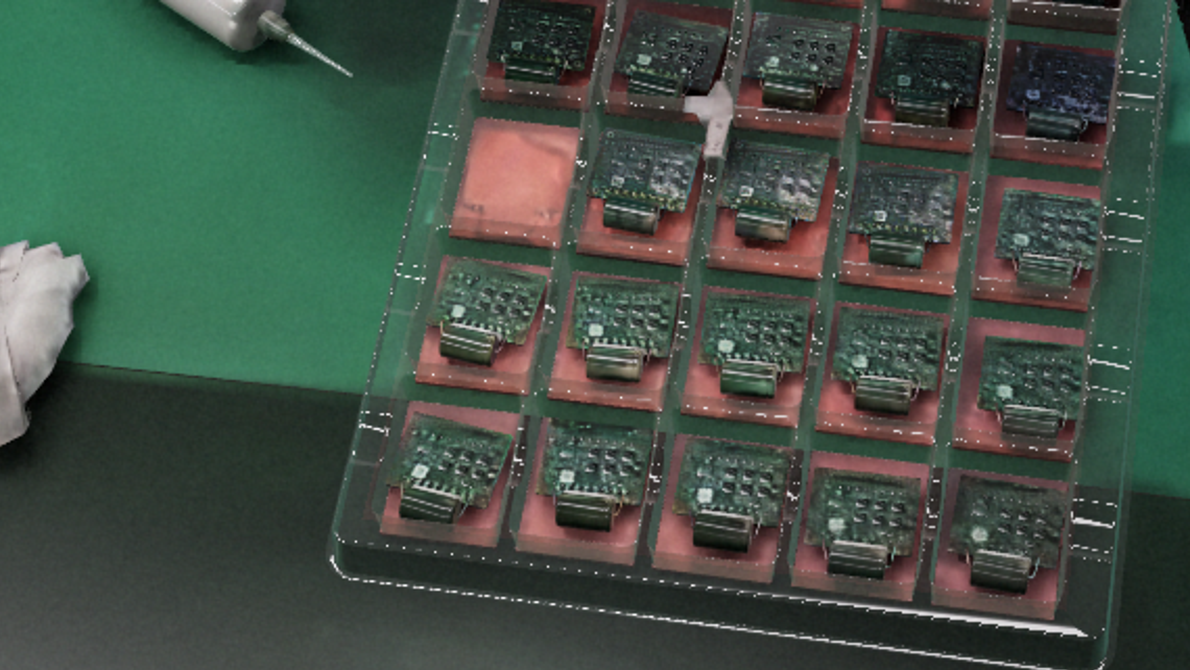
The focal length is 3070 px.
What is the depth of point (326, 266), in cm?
156.5
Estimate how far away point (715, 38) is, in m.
1.61
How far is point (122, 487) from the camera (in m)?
1.51
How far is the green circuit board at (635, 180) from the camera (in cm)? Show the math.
Real size ≈ 5.2 cm
Edges: (593, 169), (688, 195)
Size in the image = √((688 - 593)² + (195 - 169)²) = 98 px
Depth = focal length · real size / size in the image = 3070 · 5.2 / 98 = 162.9 cm
